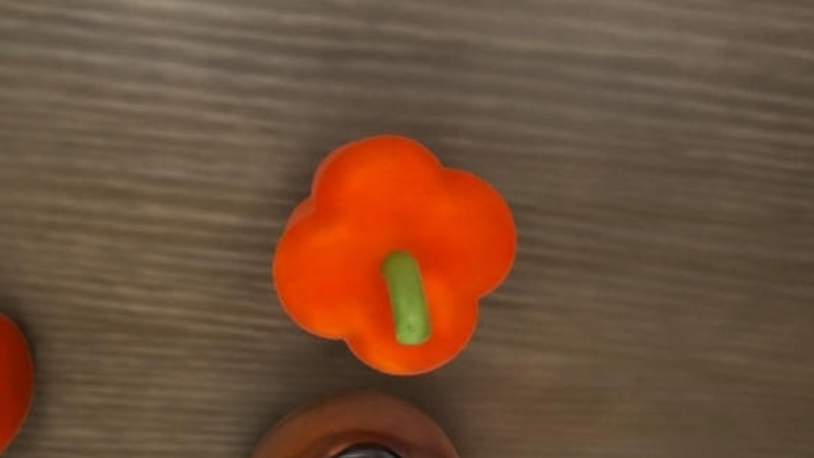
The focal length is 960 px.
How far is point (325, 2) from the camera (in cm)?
23.1
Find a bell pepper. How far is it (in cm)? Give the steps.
Position in the image: (375, 234)
Edge pixels: (344, 339), (443, 167)
Size in pixels = √((443 - 344)² + (339 - 167)²) = 198 px
Actual size ≈ 4.0 cm
Depth = focal length × actual size / size in pixels = 960 × 4.0 / 198 = 19.4 cm
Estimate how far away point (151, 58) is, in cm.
23.5
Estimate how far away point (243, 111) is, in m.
0.239
